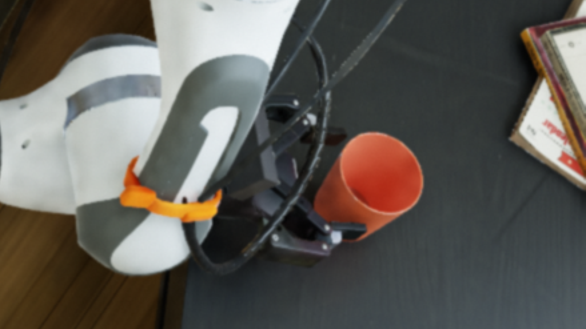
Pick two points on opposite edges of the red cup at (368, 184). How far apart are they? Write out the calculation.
Real size ≈ 7.4 cm
Opposite edges: (335, 162), (407, 210)
Size in pixels = √((407 − 335)² + (210 − 162)²) = 87 px
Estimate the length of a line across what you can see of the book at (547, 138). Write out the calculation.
Real size ≈ 4.3 cm
Opposite edges: (523, 149), (564, 132)
Size in pixels = √((564 − 523)² + (149 − 132)²) = 44 px
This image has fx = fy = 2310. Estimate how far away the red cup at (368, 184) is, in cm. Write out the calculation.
Distance = focal length × real size / size in pixels = 2310 × 7.4 / 87 = 196.5 cm
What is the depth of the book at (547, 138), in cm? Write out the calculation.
Distance = focal length × real size / size in pixels = 2310 × 4.3 / 44 = 225.8 cm
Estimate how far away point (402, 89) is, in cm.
209.2
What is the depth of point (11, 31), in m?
2.50
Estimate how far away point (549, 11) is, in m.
2.20
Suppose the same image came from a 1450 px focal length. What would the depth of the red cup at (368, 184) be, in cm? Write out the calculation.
Distance = focal length × real size / size in pixels = 1450 × 7.4 / 87 = 123.3 cm
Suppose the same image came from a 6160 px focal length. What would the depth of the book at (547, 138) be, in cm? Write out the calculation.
Distance = focal length × real size / size in pixels = 6160 × 4.3 / 44 = 602.0 cm
